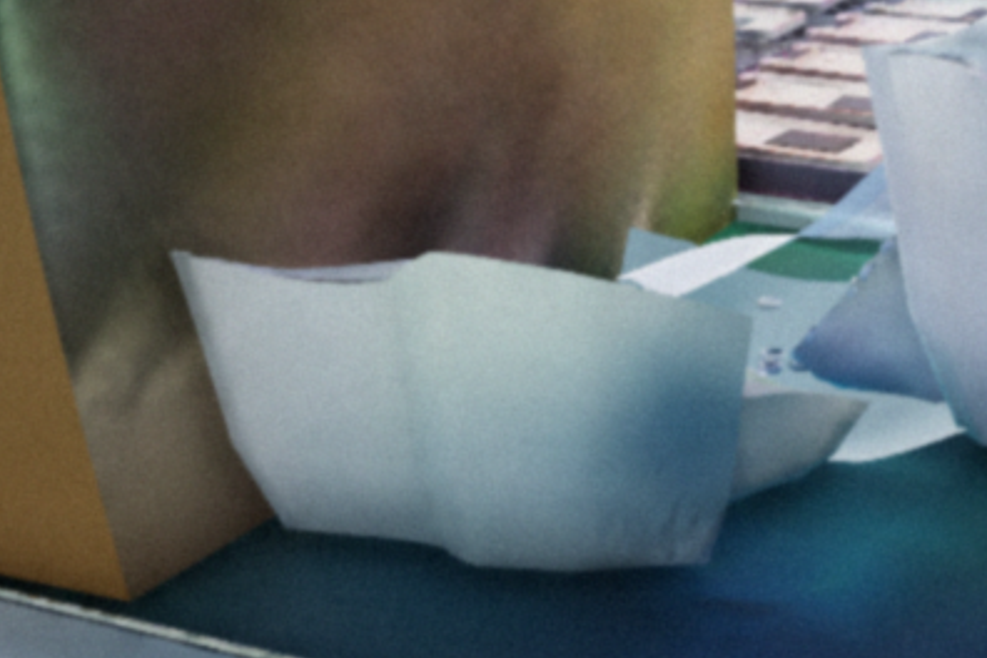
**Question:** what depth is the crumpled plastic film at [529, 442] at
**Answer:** 74.7cm.

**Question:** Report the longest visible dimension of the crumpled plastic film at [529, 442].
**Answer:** 17.2cm.

